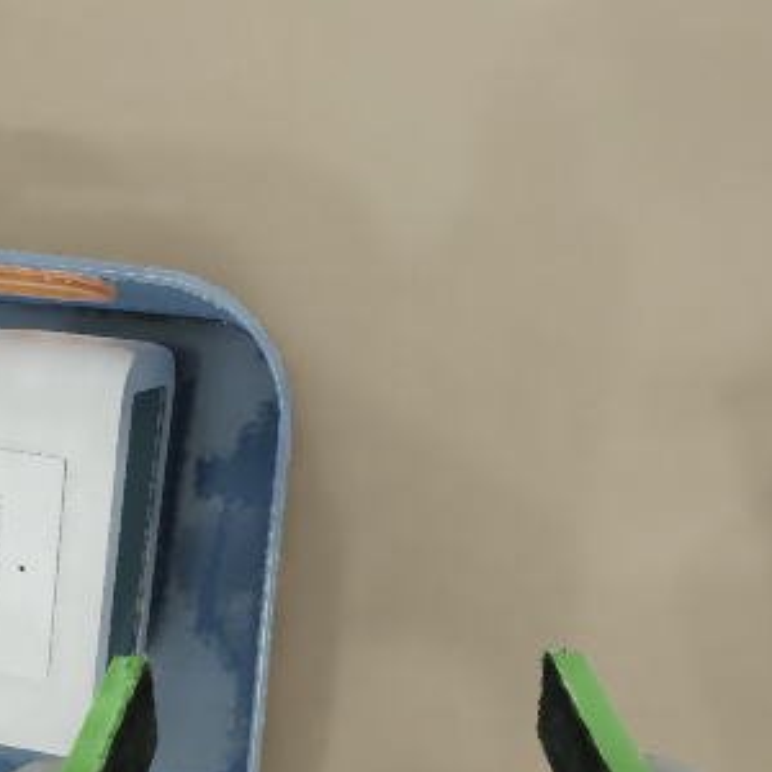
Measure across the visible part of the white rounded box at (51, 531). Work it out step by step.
Physical span ≈ 12.9 cm
Edge pixels: (27, 748), (73, 334)
Span in pixels = √((73 − 27)² + (748 − 334)²) = 417 px
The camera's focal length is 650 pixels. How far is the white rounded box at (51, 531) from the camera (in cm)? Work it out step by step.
Depth = focal length × physical span ÷ span in pixels = 650 × 12.9 ÷ 417 = 20.1 cm
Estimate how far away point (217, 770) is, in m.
0.28
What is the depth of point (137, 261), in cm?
25.5
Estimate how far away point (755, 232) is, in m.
0.25
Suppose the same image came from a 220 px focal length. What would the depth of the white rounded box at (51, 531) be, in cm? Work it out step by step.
Depth = focal length × physical span ÷ span in pixels = 220 × 12.9 ÷ 417 = 6.8 cm
